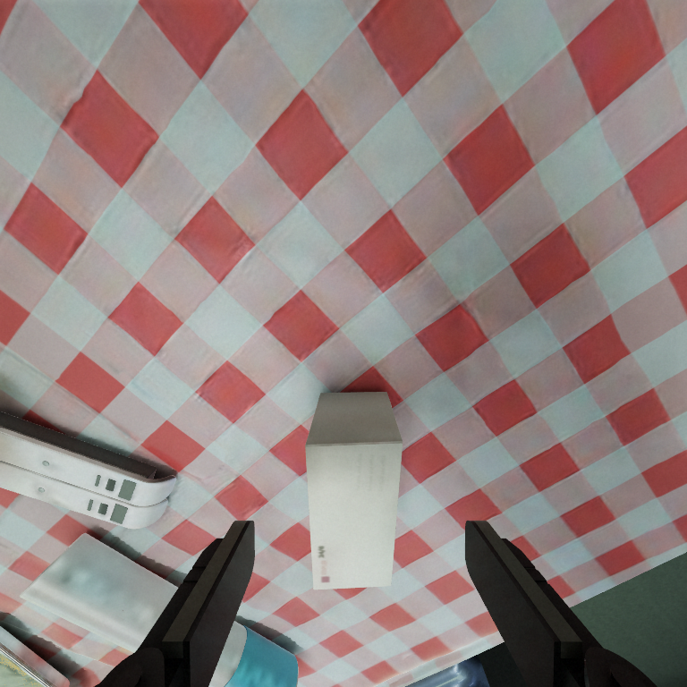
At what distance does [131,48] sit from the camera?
0.389 ft

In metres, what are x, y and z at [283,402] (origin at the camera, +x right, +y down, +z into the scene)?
(-0.049, 0.048, 0.180)

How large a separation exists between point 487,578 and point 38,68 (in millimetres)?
319

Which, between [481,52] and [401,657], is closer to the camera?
[481,52]

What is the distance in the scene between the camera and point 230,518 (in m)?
0.214

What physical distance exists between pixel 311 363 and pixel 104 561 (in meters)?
0.278

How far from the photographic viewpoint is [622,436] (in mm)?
191

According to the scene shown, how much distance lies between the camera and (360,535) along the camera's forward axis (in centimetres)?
14.1

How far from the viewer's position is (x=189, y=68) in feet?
0.398

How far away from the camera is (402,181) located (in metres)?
0.138

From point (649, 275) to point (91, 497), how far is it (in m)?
0.464

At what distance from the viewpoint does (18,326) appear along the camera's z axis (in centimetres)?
16.3

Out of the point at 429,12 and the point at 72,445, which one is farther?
the point at 72,445

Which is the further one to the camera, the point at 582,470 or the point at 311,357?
the point at 582,470

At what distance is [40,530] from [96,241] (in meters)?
0.297

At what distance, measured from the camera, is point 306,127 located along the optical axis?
129 mm

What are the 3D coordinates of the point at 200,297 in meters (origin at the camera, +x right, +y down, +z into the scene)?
(-0.102, -0.033, 0.157)
